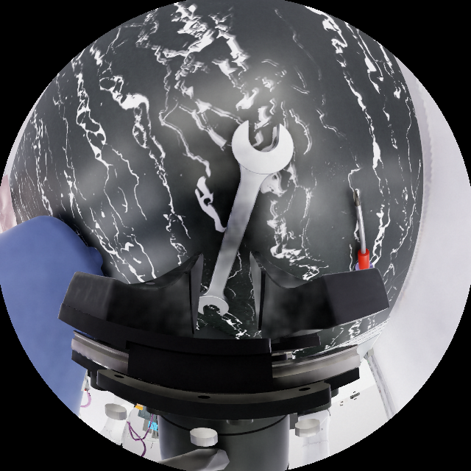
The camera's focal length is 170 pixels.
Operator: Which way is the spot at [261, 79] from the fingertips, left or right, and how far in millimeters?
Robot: Right 29 mm
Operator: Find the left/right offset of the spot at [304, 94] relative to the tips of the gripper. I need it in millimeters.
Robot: Right 66 mm
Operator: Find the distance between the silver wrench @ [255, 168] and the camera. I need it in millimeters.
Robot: Approx. 118 mm
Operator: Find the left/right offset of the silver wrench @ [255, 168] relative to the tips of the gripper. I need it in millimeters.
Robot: Right 23 mm
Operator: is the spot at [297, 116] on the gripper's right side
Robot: Yes
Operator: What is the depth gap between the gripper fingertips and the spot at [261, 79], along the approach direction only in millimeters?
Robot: Approx. 77 mm
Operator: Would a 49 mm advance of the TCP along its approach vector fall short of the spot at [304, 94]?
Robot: Yes
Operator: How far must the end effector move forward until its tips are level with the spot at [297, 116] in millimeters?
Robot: Approx. 63 mm
